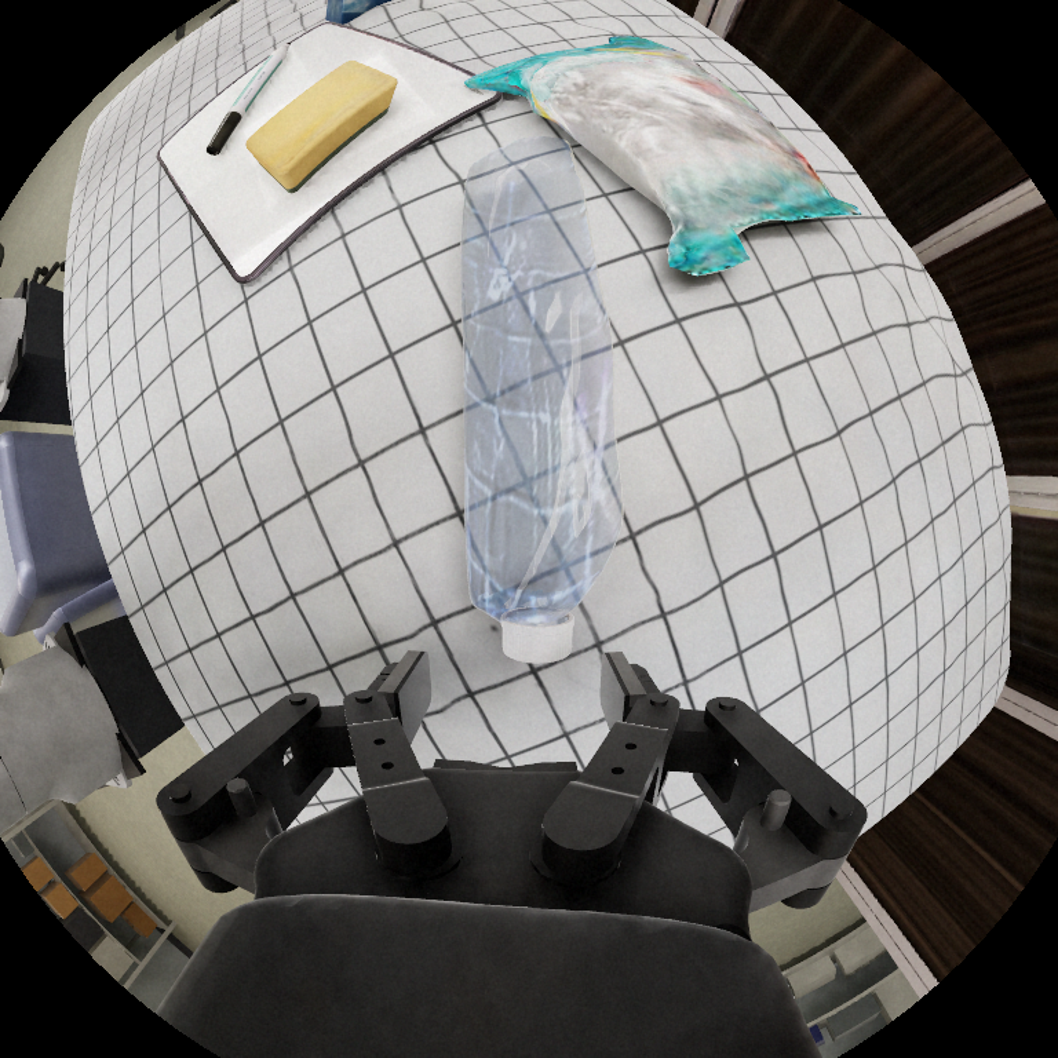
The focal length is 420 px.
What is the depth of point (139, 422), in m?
0.212
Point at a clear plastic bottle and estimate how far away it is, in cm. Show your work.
Position in the image: (537, 466)
Opposite edges: (464, 382), (614, 380)
Size in the image = sqrt((614 - 464)^2 + (382 - 380)^2) = 150 px
True size ≈ 6.7 cm
Depth = focal length * true size / size in the image = 420 * 6.7 / 150 = 18.8 cm
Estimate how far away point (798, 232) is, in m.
0.194
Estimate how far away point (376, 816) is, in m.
0.052
